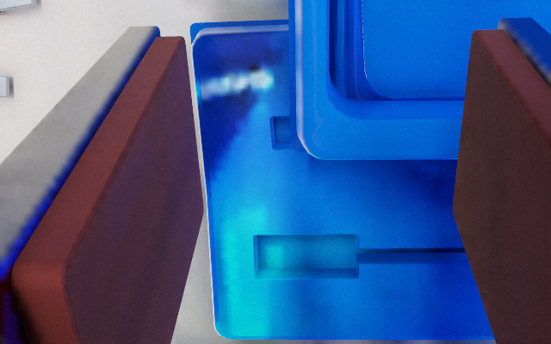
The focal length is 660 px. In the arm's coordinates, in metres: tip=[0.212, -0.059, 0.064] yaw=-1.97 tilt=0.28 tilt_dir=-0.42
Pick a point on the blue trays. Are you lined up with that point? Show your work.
Blue trays: at (375, 124)
Spot straight below the gripper: (319, 75)
Error right in the picture ≈ 0.011 m
Error up in the picture ≈ -0.011 m
Picture right, in the arm's axes = (cos(yaw), sin(yaw)) = (cos(-1.97), sin(-1.97)) = (-0.389, -0.921)
Picture up, in the arm's axes = (-sin(yaw), cos(yaw)) = (0.921, -0.389)
Move = error right × picture right + error up × picture up = 0.011 × (-0.389, -0.921) + (-0.011) × (0.921, -0.389) = (-0.014, -0.006) m
New position = tip + move = (0.212, -0.059) + (-0.014, -0.006) = (0.198, -0.065) m
Length of the move = √((-0.014)² + (-0.006)²) = 0.015 m
Lined up (within 0.02 m)? 0.015 < 0.02, so yes
